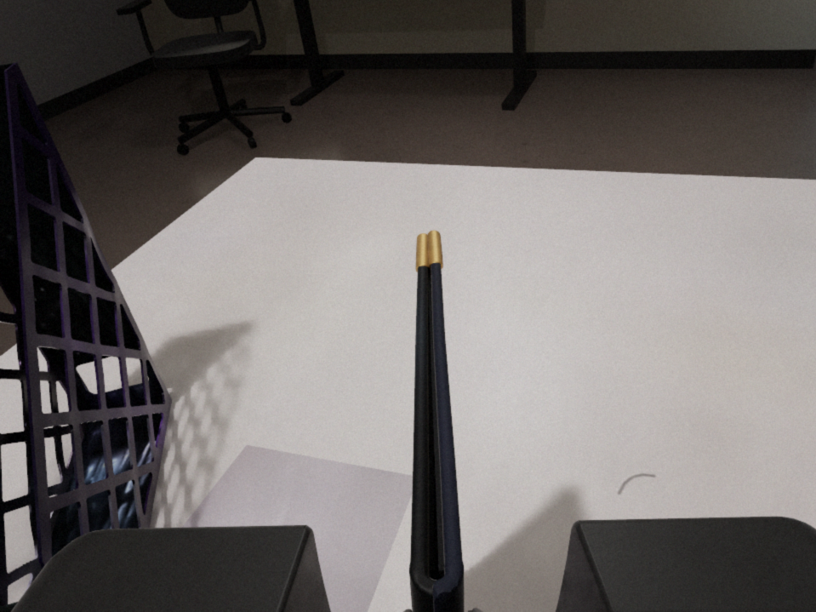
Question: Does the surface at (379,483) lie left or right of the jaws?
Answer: Pretty sure it's left.

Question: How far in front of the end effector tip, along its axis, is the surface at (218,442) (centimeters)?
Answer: About 32.5 cm along the axis.

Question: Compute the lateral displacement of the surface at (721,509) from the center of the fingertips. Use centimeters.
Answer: Maybe 19.6 cm right.

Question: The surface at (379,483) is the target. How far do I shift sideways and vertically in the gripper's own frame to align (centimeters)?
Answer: It's 4.2 cm left and 18.0 cm down.

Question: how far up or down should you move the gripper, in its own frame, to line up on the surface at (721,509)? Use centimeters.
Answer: Move the gripper 16.7 cm down.

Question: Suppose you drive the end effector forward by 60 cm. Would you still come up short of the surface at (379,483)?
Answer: No.

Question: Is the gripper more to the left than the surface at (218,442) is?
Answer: No.

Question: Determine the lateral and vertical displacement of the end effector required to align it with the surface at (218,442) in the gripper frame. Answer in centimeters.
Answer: The gripper should go 18.0 cm left and 18.2 cm down.

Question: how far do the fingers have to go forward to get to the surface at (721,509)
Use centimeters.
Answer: That'd be 22.6 cm.

